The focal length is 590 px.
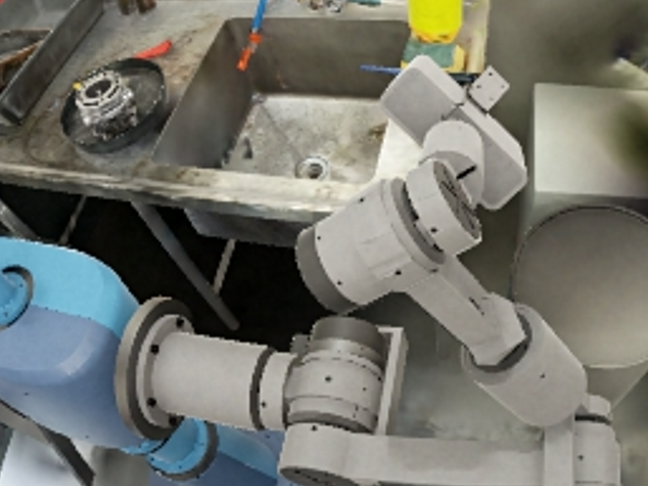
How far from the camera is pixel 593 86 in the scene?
1445 millimetres

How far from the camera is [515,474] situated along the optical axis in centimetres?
47.0

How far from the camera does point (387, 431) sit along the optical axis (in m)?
0.548

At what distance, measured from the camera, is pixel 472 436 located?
1573 mm

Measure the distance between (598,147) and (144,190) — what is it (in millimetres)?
1075

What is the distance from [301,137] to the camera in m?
1.569

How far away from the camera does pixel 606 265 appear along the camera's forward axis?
1.176 meters

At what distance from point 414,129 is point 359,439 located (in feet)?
0.957

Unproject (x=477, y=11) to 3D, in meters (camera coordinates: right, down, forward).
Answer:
(0.354, -0.544, 1.263)

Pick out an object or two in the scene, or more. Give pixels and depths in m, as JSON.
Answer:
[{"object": "yellow plastic bottle", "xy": [427, 6], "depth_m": 1.137}, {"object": "grey metal engine cylinder", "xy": [102, 99], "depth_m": 1.153}, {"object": "large grey tub", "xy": [49, 1], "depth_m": 1.628}, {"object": "black round basin", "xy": [155, 91], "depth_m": 1.298}]

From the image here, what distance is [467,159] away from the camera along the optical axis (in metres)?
0.360

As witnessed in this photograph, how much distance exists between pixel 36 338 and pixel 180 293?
1439 millimetres

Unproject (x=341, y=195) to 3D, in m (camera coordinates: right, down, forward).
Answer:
(0.032, -0.088, 1.074)

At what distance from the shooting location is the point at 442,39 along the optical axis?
3.966 feet

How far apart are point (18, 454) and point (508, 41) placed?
2.055 meters
